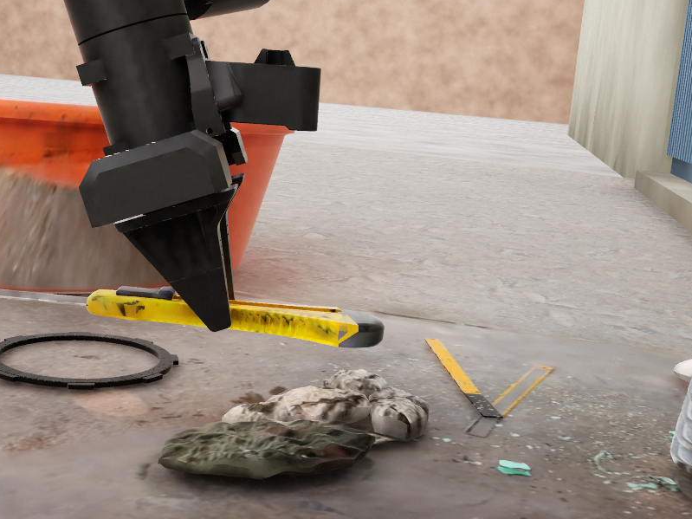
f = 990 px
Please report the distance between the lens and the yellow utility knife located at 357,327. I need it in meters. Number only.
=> 0.502
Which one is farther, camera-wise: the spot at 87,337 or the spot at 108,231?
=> spot at 108,231
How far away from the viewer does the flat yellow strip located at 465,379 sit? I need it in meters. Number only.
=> 0.651
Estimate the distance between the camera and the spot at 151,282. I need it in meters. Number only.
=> 0.829
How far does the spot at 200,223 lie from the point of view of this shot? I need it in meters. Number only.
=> 0.481
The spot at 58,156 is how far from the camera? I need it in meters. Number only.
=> 0.742
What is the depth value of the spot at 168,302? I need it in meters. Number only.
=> 0.511
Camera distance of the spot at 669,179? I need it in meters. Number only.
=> 2.257
